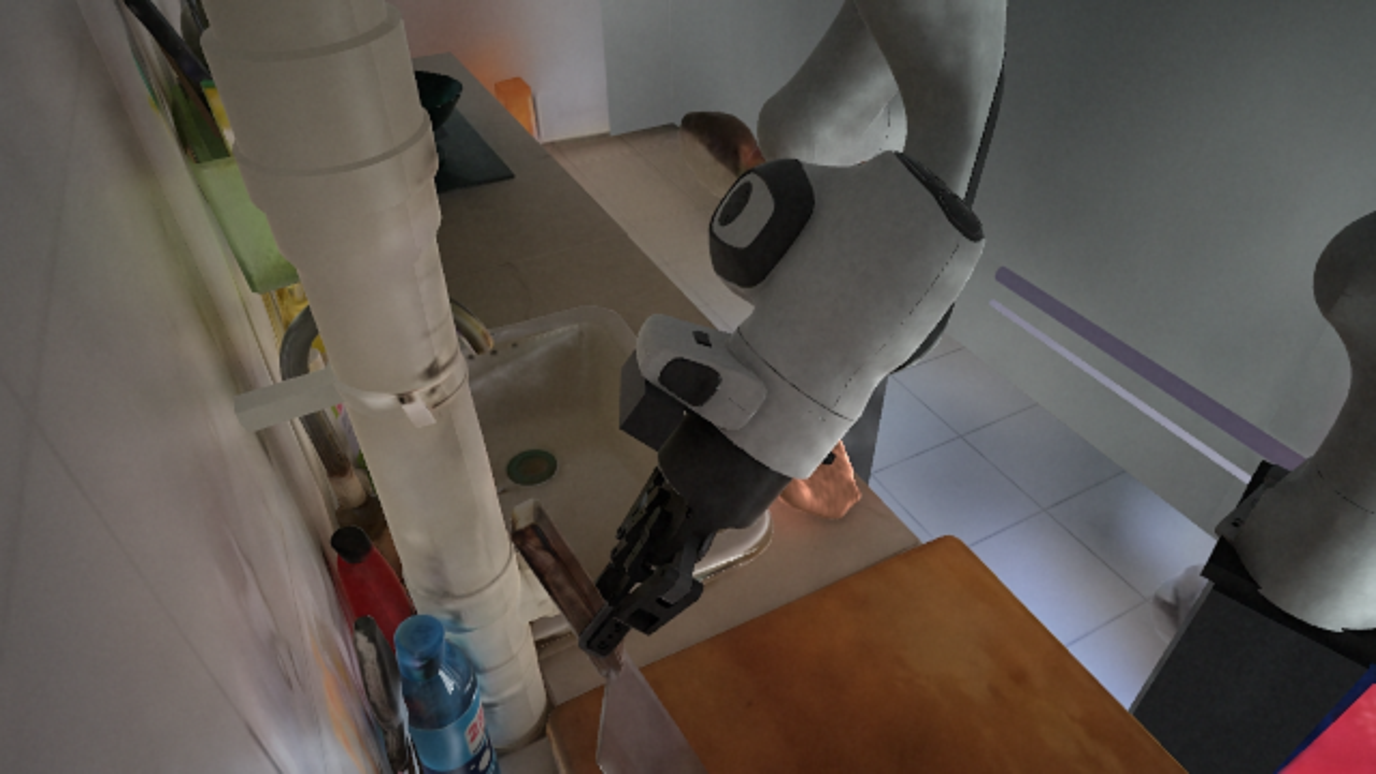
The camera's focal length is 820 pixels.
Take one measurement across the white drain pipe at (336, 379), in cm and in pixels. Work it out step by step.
Actual size ≈ 12.6 cm
Endpoints: (234, 406), (459, 347)
Apparent size = √((459 - 234)² + (406 - 347)²) = 233 px
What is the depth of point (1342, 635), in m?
0.799
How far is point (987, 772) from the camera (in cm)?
69.4
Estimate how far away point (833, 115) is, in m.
0.872
